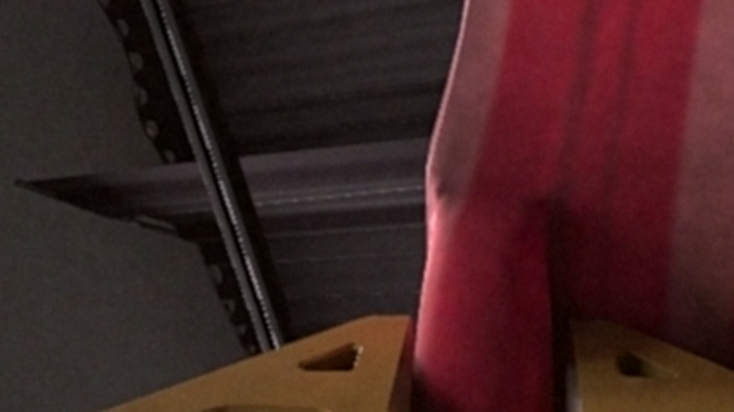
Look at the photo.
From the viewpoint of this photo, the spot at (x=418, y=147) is one thousand eight hundred seventy-nine millimetres away.
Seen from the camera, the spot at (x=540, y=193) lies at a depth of eighty-five millimetres.
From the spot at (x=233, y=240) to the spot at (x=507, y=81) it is one thousand two hundred thirty-five millimetres.
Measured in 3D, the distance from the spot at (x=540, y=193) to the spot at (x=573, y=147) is five millimetres.
